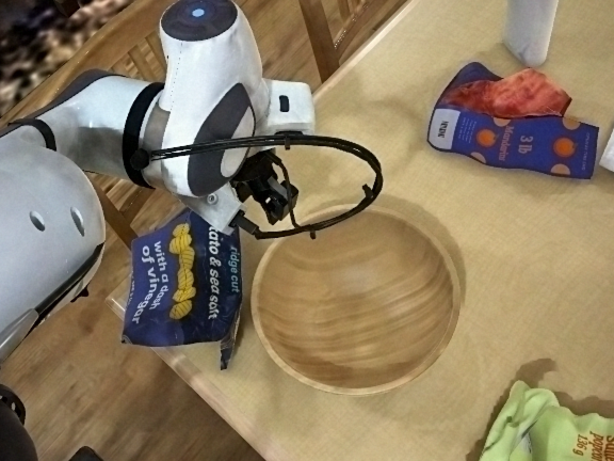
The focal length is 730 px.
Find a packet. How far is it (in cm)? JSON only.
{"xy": [563, 143], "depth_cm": 107.7}
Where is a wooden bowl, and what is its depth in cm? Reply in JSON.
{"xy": [336, 322], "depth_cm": 108.1}
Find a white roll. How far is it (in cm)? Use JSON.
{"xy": [521, 33], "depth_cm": 118.7}
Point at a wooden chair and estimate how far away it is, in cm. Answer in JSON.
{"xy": [328, 63], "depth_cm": 162.6}
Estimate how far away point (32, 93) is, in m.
2.60
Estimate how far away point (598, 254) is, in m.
1.05
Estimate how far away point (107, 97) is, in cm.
66.4
